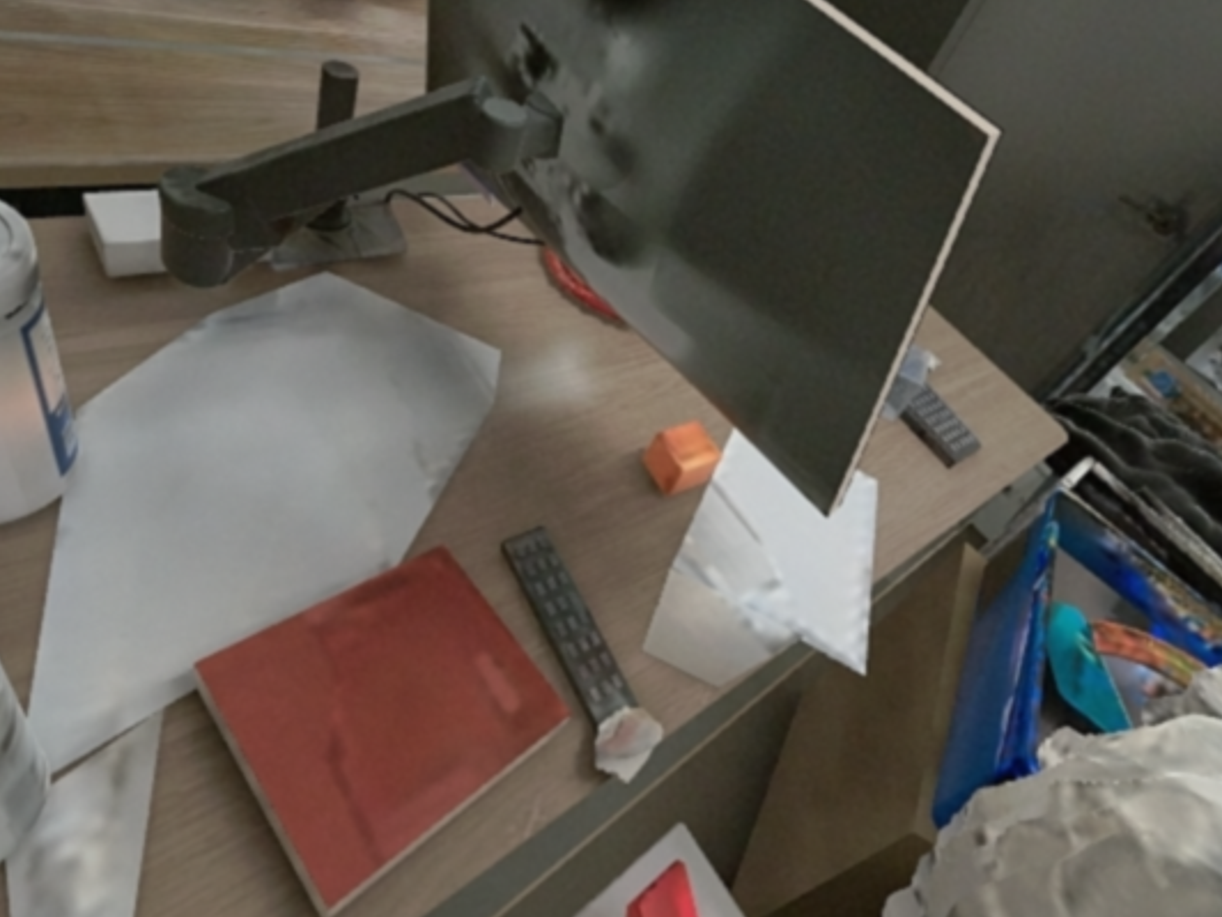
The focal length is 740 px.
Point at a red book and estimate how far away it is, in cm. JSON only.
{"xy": [331, 683], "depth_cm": 51.6}
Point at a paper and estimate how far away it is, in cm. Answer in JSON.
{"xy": [56, 867], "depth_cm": 42.3}
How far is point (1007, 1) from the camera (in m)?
2.270
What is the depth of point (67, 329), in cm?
66.2
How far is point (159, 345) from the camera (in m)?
0.688
